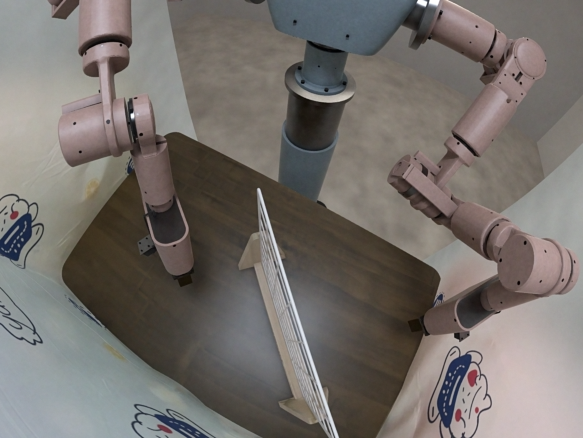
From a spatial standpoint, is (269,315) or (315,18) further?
(269,315)

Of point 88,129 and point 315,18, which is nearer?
point 88,129

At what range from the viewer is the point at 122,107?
0.22 m

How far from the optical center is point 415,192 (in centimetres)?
44.3

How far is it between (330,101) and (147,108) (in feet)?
1.53

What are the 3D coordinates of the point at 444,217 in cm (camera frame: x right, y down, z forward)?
(27.7, -0.3, 44.6)

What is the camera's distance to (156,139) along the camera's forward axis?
29.6 centimetres

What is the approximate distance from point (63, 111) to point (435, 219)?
59.2 cm

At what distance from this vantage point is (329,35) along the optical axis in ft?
1.42

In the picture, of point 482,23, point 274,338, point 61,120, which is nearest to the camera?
point 61,120

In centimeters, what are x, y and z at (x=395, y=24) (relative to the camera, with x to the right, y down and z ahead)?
(18.4, -34.4, 37.8)

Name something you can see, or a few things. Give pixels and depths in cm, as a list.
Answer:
- white wire grid panel (279, 262): 31.4 cm
- light wooden stand (251, 249): 56.2 cm

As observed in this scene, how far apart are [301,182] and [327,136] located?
8.96 inches

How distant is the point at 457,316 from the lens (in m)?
0.32

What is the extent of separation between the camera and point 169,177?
0.33 metres

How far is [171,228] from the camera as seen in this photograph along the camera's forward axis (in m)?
0.35

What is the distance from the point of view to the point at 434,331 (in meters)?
0.38

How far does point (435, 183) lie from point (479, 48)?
281 mm
